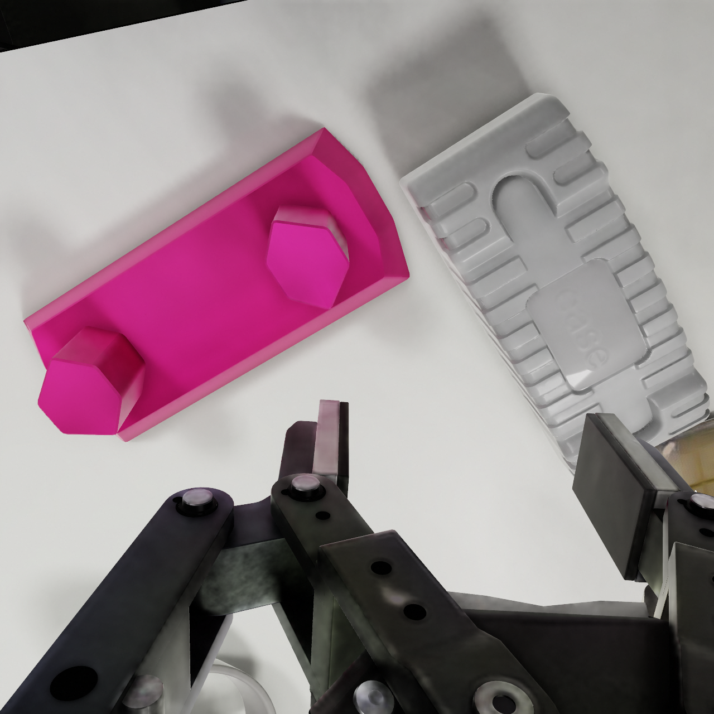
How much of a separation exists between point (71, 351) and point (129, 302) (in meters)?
0.030

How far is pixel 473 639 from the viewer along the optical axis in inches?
3.14

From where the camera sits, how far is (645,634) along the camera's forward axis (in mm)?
91

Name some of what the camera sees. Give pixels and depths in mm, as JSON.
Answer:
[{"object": "grey block", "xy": [563, 237], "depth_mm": 212}, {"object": "magenta holder", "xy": [299, 240], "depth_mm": 209}]

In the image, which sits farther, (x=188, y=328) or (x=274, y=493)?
(x=188, y=328)

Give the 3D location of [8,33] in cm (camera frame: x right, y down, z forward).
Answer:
(-39.5, -36.7, 74.8)

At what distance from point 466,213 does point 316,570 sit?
0.143m

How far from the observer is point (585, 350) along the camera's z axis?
223 millimetres

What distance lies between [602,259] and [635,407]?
0.060 meters

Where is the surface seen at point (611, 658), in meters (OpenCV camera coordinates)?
(0.033, 0.040, 0.087)

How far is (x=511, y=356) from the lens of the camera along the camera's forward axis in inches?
8.81

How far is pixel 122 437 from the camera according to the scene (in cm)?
27.8

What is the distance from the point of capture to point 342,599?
0.091 metres

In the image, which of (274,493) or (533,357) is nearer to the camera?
(274,493)

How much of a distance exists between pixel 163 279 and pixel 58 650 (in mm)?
182

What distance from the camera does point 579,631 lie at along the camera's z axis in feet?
0.299

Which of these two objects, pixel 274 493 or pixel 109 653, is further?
pixel 274 493

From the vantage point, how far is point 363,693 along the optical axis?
7.8 centimetres
